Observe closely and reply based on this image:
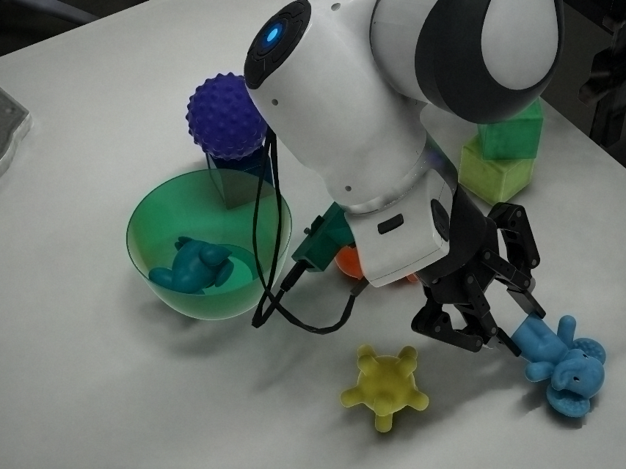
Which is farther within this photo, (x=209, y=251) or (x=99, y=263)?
(x=99, y=263)

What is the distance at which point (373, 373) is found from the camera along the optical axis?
2.594ft

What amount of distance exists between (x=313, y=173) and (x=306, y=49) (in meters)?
0.40

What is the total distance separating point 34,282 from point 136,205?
133mm

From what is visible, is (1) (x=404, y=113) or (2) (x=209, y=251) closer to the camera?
(1) (x=404, y=113)

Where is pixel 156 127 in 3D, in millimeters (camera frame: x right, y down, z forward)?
(-177, -121, 1079)

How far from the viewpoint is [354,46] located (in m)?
0.65

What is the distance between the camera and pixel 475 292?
76.8 centimetres

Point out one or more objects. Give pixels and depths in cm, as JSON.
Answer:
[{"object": "blue toy", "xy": [563, 355], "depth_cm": 81.8}, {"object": "light green block", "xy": [495, 174], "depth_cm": 94.8}, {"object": "yellow spiky toy", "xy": [385, 381], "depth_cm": 78.8}]

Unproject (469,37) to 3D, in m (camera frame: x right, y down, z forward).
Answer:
(0.096, -0.121, 0.582)

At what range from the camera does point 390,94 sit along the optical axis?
0.67 meters

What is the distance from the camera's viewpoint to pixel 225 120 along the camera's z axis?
90.8 cm

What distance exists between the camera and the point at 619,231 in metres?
0.95

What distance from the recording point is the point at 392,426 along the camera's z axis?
82.2cm

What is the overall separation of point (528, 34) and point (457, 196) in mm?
165

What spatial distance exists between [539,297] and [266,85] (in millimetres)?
395

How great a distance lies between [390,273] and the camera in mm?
673
